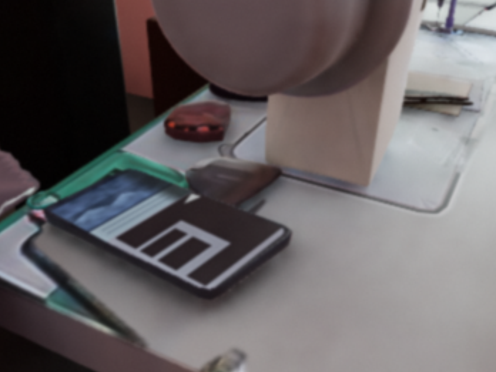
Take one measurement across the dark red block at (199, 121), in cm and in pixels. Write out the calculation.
Real span ≈ 5.8 cm
Edges: (163, 121), (229, 121)
Apparent span = 229 - 163 = 66 px
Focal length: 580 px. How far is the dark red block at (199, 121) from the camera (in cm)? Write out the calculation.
Distance = focal length * real span / apparent span = 580 * 5.8 / 66 = 51.0 cm
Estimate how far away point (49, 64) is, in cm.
82.2
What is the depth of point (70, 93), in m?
0.855
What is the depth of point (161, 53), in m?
1.430
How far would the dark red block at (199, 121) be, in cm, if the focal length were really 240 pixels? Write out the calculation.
Distance = focal length * real span / apparent span = 240 * 5.8 / 66 = 21.1 cm
